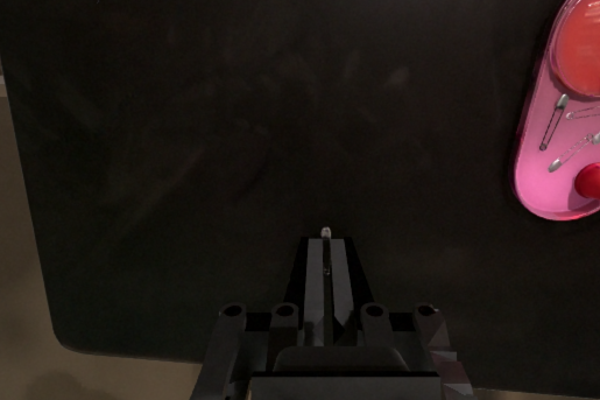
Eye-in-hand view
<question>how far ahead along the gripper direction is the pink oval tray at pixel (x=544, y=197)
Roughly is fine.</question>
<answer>0.02 m</answer>
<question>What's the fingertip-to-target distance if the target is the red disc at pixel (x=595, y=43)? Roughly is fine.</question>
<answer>0.17 m</answer>
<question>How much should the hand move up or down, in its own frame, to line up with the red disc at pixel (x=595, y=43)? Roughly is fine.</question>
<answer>up: 0.11 m</answer>
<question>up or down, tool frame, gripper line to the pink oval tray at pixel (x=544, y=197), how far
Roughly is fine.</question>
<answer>up: 0.03 m</answer>
